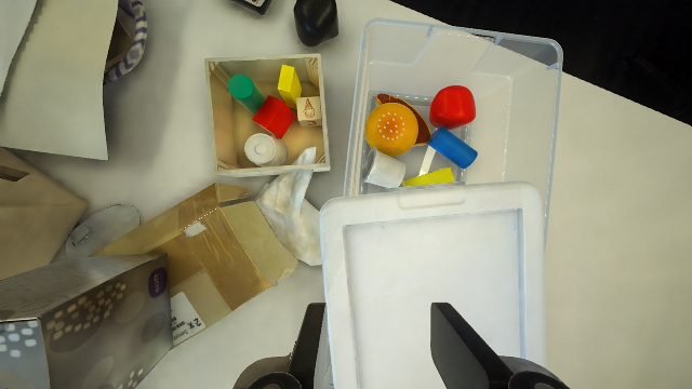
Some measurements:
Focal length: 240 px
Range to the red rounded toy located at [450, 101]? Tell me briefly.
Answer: I'd estimate 29.3 centimetres.
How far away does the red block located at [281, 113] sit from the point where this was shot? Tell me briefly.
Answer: Approximately 30.3 centimetres.
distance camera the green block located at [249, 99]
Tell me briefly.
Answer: Depth: 27.8 centimetres.
